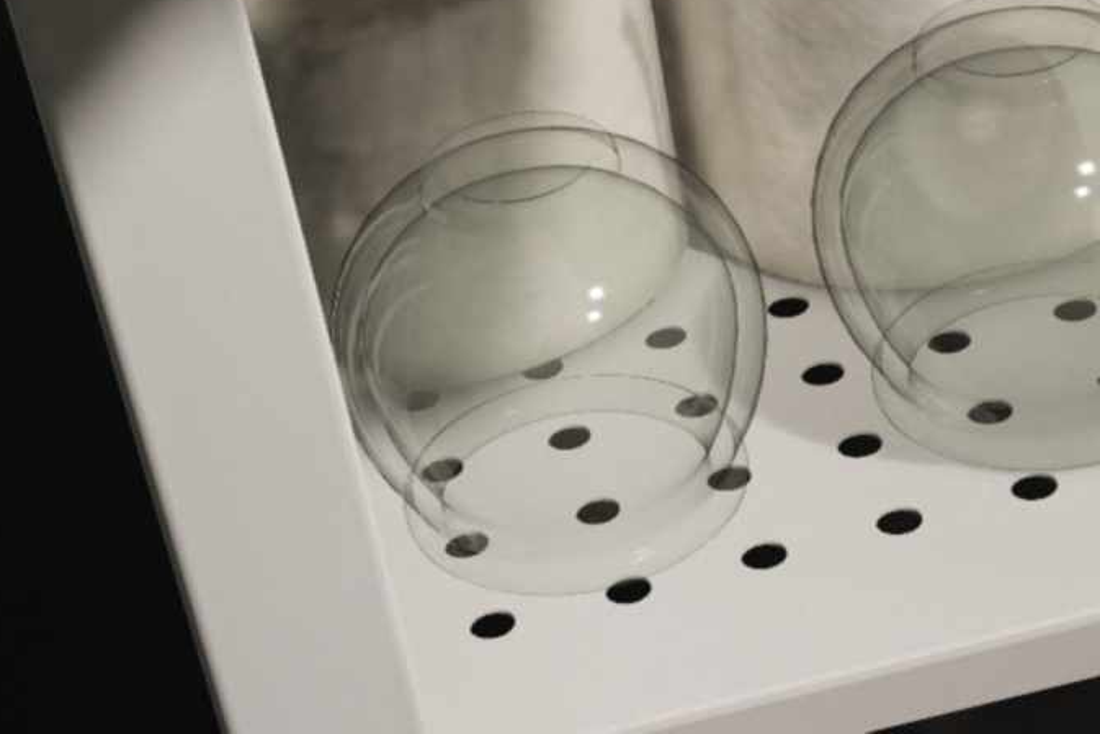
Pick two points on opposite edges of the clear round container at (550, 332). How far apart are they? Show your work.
Real size ~ 8.7 cm
Edges: (497, 116), (614, 586)
Size in pixels = sqrt((614 - 497)**2 + (586 - 116)**2) = 484 px
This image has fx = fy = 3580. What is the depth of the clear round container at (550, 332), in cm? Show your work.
Depth = focal length * real size / size in pixels = 3580 * 8.7 / 484 = 64.4 cm
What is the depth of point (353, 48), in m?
0.666
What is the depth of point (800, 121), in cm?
69.0
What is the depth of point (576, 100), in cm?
68.4
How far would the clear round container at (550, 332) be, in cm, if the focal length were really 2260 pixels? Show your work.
Depth = focal length * real size / size in pixels = 2260 * 8.7 / 484 = 40.6 cm
